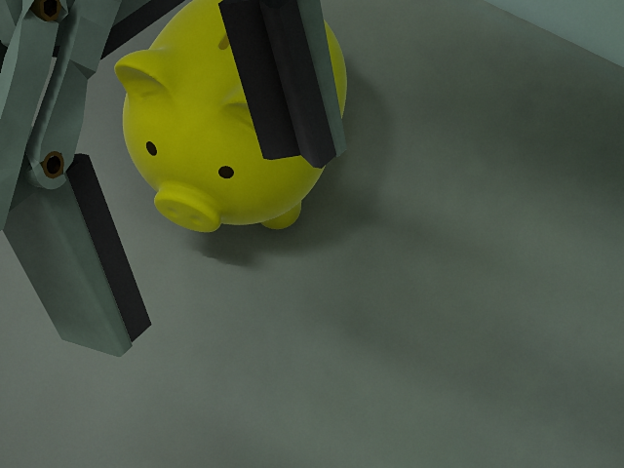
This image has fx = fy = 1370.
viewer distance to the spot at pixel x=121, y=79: 56 centimeters
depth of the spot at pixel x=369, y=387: 58 centimeters
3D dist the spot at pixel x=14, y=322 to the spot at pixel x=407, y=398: 18 centimeters
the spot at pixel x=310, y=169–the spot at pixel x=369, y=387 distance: 10 centimeters
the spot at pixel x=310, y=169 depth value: 57 centimeters
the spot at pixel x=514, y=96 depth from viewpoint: 64 centimeters
